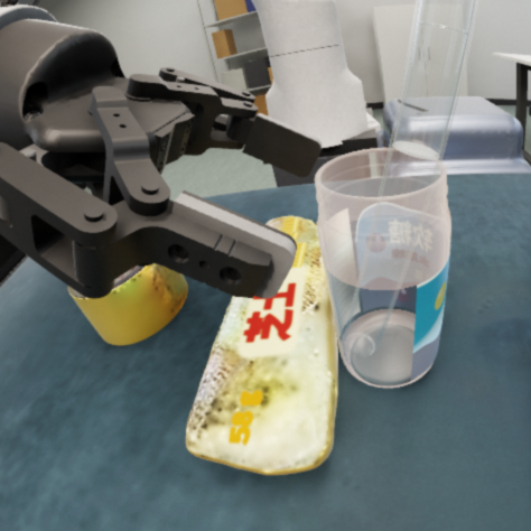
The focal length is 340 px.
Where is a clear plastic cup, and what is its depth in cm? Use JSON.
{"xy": [378, 245], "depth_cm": 11.5}
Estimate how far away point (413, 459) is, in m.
0.140
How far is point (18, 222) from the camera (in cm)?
6.9
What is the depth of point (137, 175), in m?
0.086
